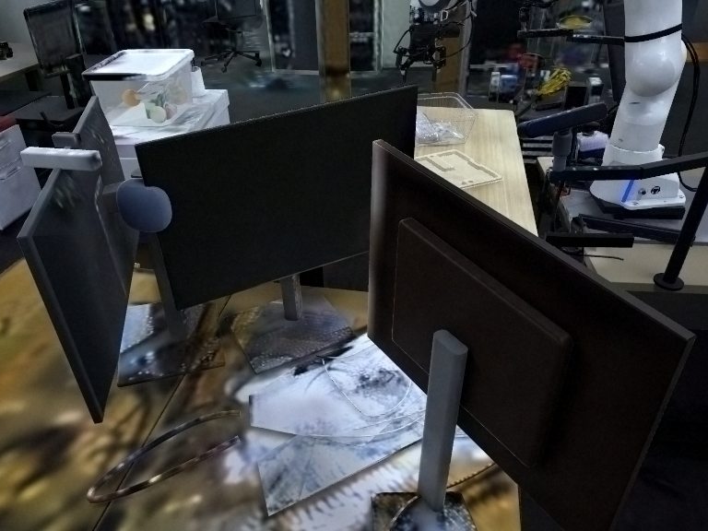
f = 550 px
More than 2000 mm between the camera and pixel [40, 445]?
Nope
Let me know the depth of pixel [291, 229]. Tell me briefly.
Pixel [291, 229] sits about 1057 mm away.
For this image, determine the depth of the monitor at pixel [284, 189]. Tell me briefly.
It's about 1003 mm away.
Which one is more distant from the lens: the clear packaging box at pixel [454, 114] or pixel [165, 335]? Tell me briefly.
I'd go with the clear packaging box at pixel [454, 114].
